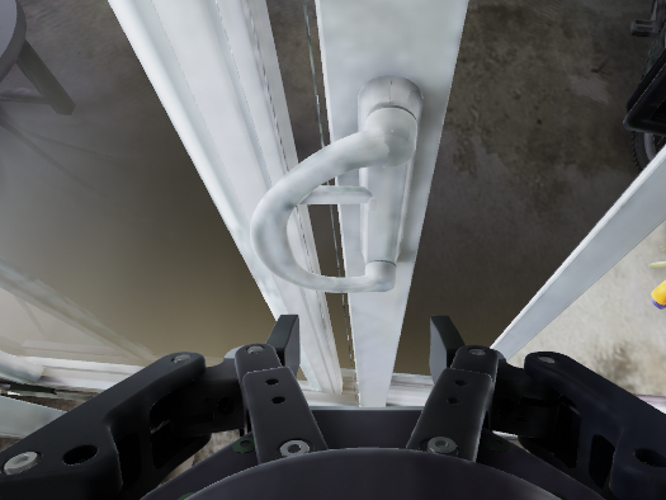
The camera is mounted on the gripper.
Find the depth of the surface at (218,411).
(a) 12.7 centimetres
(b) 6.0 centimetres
(a)
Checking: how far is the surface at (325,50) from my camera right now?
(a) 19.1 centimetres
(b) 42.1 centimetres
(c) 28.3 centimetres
(a)
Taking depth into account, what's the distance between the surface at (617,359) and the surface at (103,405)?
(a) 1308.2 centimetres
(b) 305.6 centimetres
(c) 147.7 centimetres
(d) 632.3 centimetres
(c)
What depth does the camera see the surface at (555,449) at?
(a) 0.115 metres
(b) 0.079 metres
(a)
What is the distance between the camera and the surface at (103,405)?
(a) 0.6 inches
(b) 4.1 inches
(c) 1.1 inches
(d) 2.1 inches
(b)
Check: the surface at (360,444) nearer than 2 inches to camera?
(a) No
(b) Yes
(a)
